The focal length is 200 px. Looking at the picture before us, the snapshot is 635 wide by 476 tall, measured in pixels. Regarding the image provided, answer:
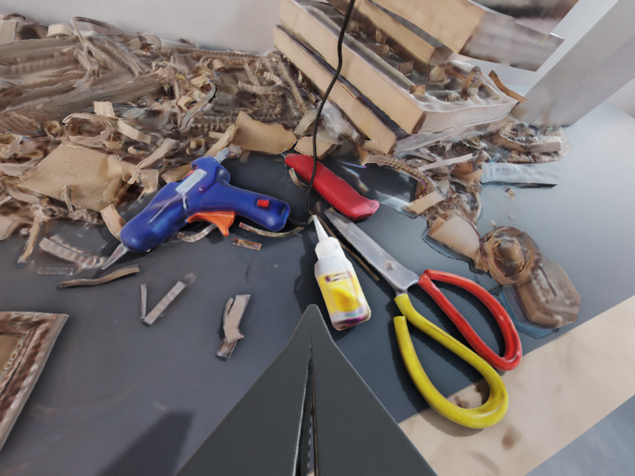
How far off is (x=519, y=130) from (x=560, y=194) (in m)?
0.179

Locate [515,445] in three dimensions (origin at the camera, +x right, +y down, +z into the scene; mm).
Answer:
(154, 161, 158)

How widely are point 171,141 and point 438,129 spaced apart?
26.0 centimetres

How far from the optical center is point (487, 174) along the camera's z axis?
0.321 meters

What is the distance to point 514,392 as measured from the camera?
178 mm

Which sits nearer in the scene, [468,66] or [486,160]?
[468,66]

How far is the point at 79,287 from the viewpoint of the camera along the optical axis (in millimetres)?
152

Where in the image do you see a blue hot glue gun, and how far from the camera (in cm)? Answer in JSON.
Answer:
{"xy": [217, 199], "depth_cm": 18.4}

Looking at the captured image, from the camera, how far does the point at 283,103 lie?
30.7cm

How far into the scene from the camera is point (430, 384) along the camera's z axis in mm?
156

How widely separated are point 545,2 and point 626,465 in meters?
1.642

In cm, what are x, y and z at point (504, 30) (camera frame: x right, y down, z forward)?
(15.4, -17.1, 16.9)

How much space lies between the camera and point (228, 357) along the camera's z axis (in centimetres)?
14.6

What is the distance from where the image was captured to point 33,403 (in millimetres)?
120

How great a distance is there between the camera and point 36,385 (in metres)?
0.124

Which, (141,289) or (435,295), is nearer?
(141,289)

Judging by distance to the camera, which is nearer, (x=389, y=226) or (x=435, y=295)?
(x=435, y=295)

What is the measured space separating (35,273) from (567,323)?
47.1 centimetres
